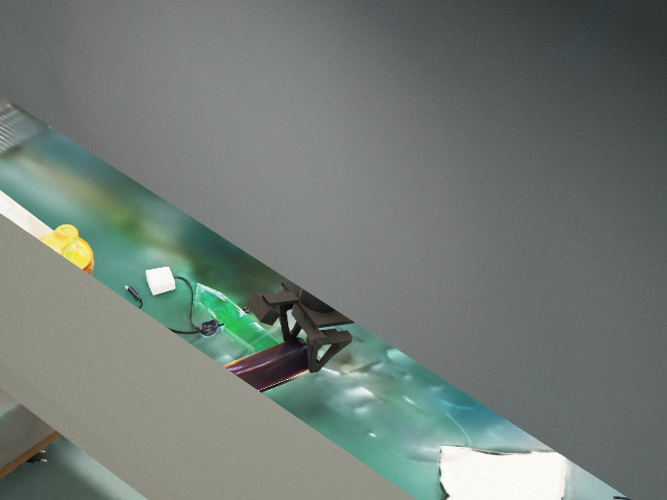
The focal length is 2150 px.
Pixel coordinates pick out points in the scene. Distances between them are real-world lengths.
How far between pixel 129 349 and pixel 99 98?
118.3cm

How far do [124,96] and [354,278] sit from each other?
406 mm

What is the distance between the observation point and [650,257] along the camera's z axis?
2141 mm

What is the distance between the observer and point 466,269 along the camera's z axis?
7.797 feet

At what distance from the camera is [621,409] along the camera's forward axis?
90.66 inches

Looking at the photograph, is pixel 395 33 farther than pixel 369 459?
No

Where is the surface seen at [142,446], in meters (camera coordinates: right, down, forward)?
(-0.138, 0.141, 1.549)

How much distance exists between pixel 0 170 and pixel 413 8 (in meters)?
1.46

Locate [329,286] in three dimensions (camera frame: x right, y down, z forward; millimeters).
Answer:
(-5, 45, 2599)

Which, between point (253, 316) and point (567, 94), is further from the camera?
point (253, 316)

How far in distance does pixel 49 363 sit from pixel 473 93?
738 mm

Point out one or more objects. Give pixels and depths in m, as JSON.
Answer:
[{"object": "white block", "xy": [165, 279], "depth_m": 3.289}]

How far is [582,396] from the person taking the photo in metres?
2.34

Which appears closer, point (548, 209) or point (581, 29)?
point (581, 29)

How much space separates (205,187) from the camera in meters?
2.69

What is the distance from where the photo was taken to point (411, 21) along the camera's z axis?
2226mm

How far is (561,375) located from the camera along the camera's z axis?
2349 millimetres

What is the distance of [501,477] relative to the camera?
2988mm
